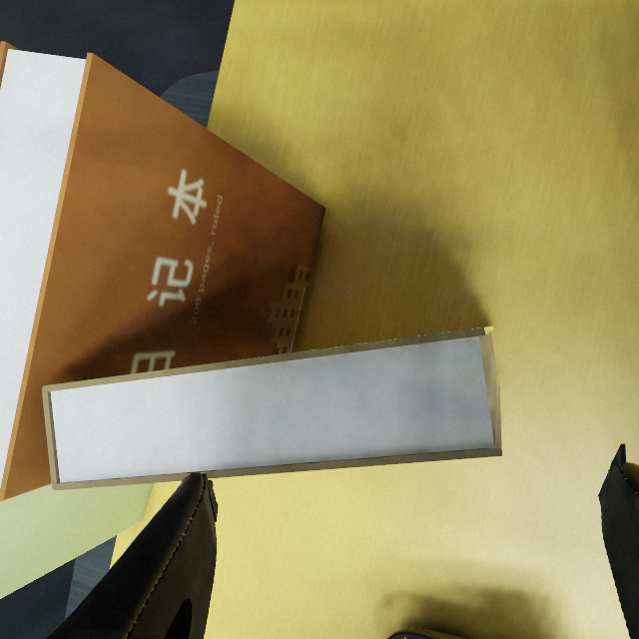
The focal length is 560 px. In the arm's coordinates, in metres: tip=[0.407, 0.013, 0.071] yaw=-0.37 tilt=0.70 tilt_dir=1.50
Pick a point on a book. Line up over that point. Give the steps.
Book: pixel (254, 419)
Where the gripper would land: (447, 424)
Error right in the picture ≈ -0.064 m
Error up in the picture ≈ -0.001 m
Picture right, in the arm's axes = (cos(yaw), sin(yaw)) = (cos(-0.37), sin(-0.37)) = (0.932, -0.362)
Picture up, in the arm's axes = (-sin(yaw), cos(yaw)) = (0.362, 0.932)
Move = error right × picture right + error up × picture up = -0.064 × (0.932, -0.362) + (-0.001) × (0.362, 0.932) = (-0.060, 0.022) m
Target = tip + move = (0.407, 0.013) + (-0.060, 0.022) = (0.347, 0.035) m
Length of the move = √((-0.060)² + 0.022²) = 0.064 m
Lined up already (within 0.02 m)? 0.064 ≥ 0.02, so no
